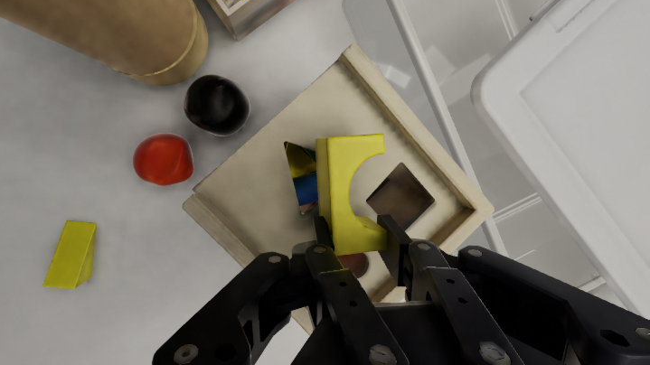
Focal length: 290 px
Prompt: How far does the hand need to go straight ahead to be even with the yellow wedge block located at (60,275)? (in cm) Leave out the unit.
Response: 10.4

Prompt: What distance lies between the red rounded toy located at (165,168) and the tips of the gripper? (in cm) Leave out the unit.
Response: 17.9

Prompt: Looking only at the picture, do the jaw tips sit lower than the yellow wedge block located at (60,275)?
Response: no

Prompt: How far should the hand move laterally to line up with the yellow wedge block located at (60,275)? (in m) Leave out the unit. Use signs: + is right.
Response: -0.262

